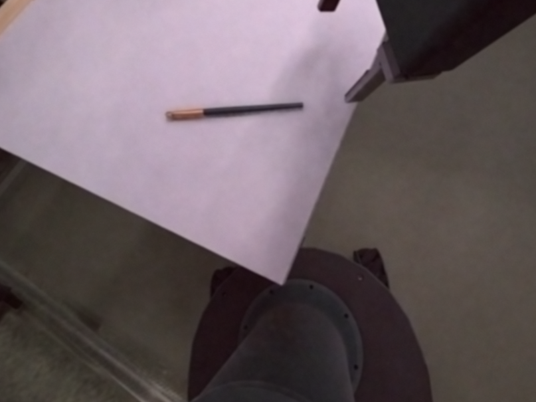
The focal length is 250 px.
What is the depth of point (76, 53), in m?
0.33
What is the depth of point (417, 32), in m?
0.13
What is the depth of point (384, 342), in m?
0.50
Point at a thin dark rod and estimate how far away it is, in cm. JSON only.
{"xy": [242, 109], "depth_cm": 26.0}
